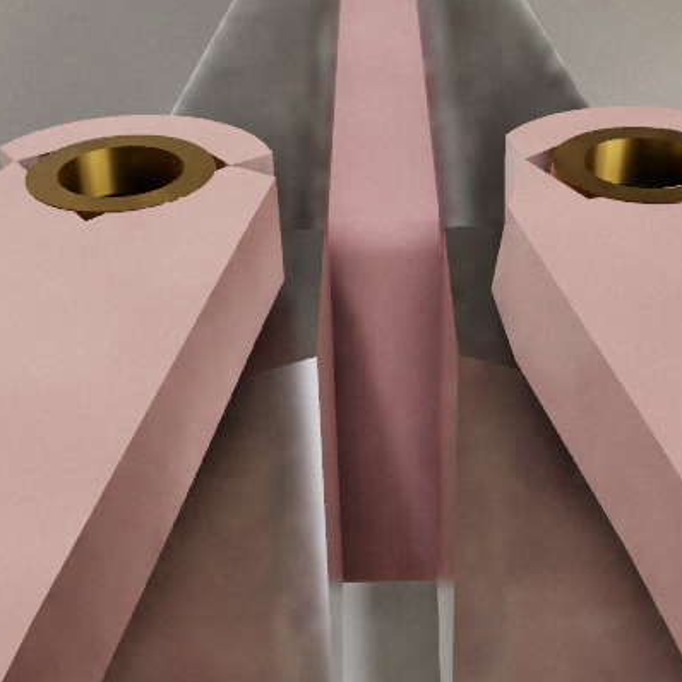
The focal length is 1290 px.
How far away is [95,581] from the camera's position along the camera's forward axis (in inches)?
1.08

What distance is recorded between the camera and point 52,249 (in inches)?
1.46

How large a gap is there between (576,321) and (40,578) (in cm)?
1.5

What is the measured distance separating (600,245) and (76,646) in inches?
0.73

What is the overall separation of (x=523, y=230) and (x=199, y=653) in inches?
0.77

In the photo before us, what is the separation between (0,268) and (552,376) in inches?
0.61

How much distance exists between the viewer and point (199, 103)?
0.060 meters

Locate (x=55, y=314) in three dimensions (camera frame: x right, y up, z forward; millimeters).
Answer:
(-7, 1, 34)

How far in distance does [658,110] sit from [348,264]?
0.55 inches

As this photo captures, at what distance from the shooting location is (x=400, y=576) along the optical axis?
6.1cm

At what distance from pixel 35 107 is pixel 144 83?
0.039 feet

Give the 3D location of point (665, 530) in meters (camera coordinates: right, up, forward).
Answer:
(0.007, -0.004, 0.028)

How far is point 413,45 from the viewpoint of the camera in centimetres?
6.9

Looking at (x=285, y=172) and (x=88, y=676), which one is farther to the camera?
(x=285, y=172)

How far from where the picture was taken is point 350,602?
0.114 metres

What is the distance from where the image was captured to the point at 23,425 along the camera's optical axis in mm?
30

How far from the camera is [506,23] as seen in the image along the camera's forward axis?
0.070 meters

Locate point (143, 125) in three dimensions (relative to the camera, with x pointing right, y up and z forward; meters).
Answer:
(-0.007, 0.007, 0.045)

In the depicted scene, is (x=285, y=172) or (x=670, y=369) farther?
(x=285, y=172)

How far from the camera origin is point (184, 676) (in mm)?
46
